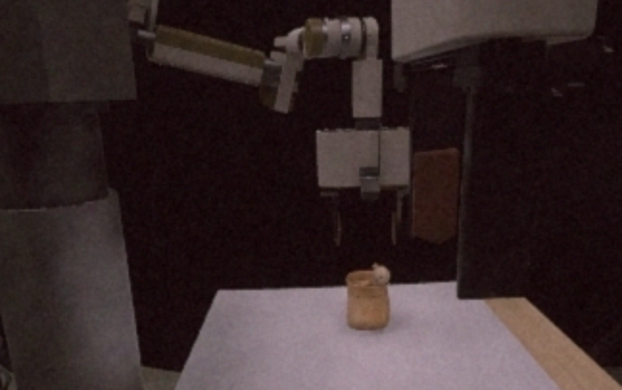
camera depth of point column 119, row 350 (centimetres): 66
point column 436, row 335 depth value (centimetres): 82
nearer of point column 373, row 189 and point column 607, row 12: point column 373, row 189
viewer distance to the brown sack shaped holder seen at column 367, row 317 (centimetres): 83
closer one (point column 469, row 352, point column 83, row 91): point column 83, row 91
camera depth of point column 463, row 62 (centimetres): 19
